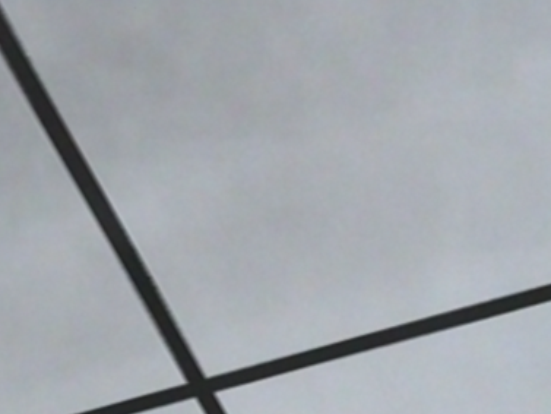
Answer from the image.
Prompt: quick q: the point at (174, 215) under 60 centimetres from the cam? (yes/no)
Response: Yes.

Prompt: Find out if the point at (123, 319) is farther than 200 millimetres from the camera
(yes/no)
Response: Yes.

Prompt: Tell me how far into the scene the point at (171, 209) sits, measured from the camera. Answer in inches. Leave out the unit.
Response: 12.0

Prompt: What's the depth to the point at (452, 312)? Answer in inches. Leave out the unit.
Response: 12.4

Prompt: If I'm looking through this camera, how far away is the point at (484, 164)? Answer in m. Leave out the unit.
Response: 0.296

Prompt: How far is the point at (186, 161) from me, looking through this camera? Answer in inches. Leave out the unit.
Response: 11.7

